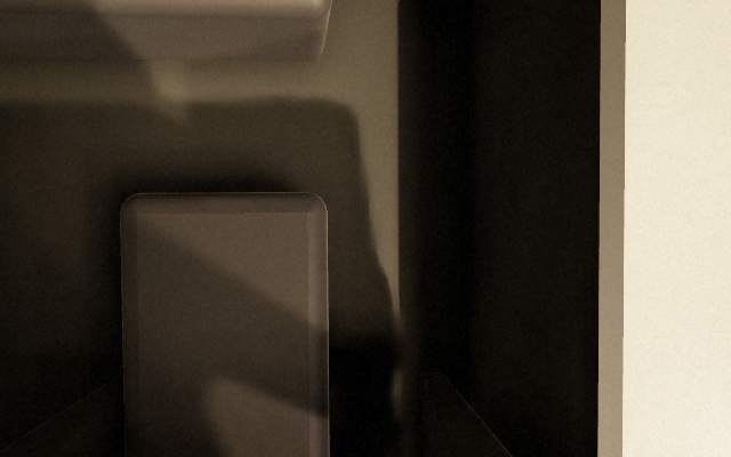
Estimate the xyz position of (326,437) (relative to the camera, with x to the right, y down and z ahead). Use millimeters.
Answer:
(-6, 31, 100)

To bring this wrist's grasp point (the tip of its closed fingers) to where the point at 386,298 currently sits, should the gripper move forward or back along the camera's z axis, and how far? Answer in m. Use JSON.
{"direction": "forward", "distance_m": 0.019}

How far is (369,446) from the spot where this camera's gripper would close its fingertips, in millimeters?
28

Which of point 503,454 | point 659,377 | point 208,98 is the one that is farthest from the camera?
point 659,377

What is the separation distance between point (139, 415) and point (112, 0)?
58mm

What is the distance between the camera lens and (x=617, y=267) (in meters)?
0.08

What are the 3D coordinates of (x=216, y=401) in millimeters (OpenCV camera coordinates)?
(-21, 25, 97)

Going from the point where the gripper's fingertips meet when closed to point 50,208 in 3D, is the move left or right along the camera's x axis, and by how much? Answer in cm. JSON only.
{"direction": "left", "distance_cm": 4.5}

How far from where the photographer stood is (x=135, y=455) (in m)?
0.10

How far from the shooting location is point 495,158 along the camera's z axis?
0.12 meters

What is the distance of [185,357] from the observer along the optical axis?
9.7 centimetres

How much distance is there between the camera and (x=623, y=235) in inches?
3.07

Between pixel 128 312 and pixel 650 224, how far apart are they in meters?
0.11

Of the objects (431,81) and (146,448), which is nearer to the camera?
(146,448)

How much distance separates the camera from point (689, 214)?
5.91 inches

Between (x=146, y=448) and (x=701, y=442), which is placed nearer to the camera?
(x=146, y=448)

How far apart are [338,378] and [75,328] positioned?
5.1 cm

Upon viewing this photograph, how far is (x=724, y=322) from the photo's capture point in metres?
0.15

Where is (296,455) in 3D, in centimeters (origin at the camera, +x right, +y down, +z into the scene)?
(-1.0, 3.3, 9.9)

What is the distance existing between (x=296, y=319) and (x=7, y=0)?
0.06 m

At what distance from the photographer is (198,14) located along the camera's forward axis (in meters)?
0.10

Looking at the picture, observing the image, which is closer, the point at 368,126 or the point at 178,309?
the point at 178,309

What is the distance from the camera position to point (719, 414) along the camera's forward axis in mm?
153

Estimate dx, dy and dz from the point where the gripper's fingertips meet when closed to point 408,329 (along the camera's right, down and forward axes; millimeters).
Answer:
(22, -9, 20)

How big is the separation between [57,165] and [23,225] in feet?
0.04

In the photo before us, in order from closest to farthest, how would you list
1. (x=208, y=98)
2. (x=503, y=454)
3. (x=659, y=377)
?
(x=503, y=454) < (x=208, y=98) < (x=659, y=377)

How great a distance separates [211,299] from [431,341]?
0.05m
